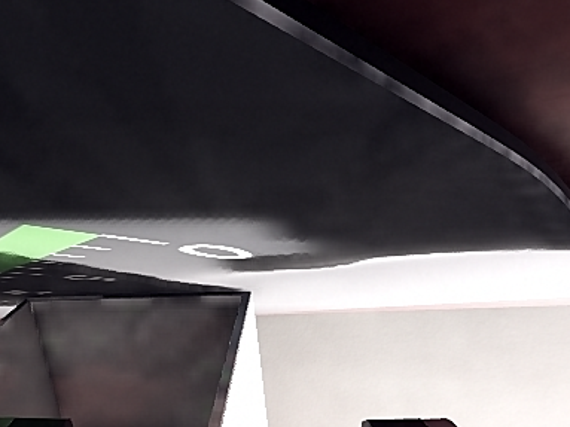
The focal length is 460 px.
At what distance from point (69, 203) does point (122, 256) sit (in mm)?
36

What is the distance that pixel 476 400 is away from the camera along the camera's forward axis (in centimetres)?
35.3

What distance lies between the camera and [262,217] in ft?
0.186

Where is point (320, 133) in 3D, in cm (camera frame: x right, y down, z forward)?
(0.2, -0.5, 3.3)

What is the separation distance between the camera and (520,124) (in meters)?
0.042

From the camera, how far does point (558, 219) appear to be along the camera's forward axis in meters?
0.052

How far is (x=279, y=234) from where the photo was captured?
0.215ft

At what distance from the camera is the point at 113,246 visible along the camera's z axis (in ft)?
0.231

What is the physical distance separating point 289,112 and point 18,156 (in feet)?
0.070

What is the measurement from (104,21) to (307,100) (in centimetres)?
1.3

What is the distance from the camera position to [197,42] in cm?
2.1

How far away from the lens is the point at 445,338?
14.55 inches

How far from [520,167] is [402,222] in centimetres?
1.8

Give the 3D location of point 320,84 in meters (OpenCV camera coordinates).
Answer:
(0.002, -0.007, 0.026)

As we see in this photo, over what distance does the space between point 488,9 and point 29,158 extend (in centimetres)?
3.2

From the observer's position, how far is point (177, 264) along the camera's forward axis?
9.0cm

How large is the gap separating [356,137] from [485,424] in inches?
14.64

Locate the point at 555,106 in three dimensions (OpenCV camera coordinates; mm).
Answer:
(19, -8, 39)
